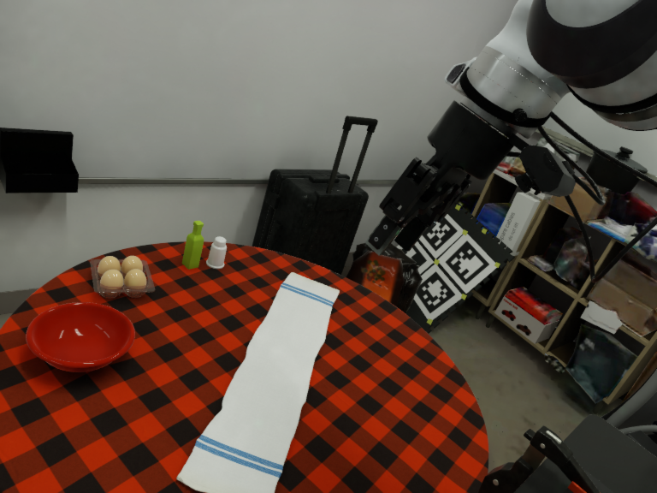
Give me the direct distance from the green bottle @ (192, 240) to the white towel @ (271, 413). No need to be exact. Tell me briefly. Estimated: 0.47 m.
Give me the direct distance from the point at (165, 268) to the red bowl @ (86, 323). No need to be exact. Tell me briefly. Estimated: 0.28 m.
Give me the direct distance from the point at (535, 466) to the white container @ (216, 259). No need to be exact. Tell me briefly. Estimated: 0.81 m.
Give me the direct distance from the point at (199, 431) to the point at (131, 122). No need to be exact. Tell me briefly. Estimated: 1.34 m.
